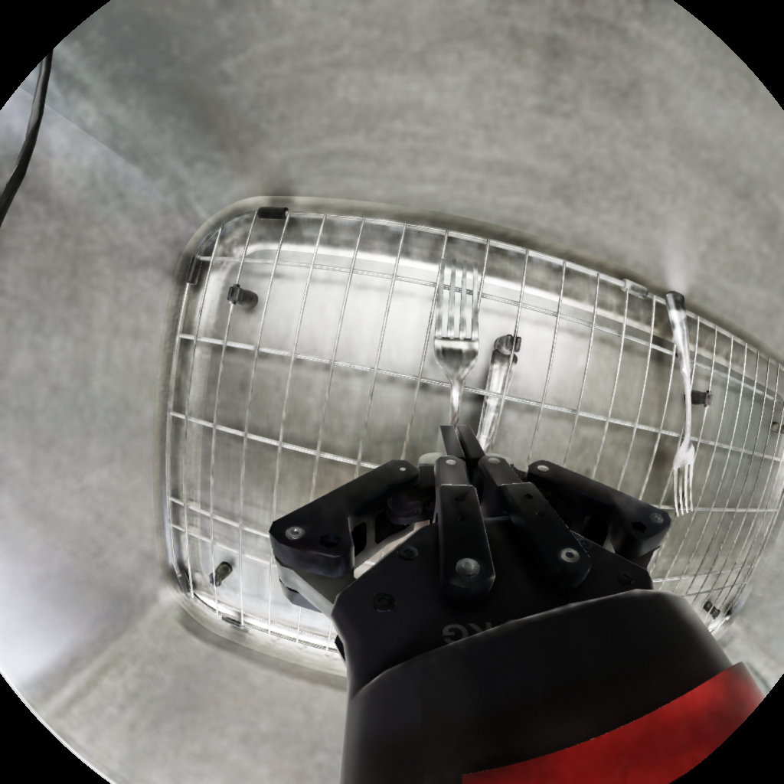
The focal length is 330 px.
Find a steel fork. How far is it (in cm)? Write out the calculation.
Location: (455, 355)
Opposite edges: (433, 343), (479, 343)
Apparent size = 479 − 433 = 46 px
True size ≈ 2.4 cm
Depth = focal length × true size ÷ apparent size = 330 × 2.4 ÷ 46 = 17.2 cm
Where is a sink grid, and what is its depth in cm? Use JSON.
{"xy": [225, 570], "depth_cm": 24.0}
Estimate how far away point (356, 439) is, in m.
0.234
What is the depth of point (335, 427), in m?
0.233
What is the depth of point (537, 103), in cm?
8.2
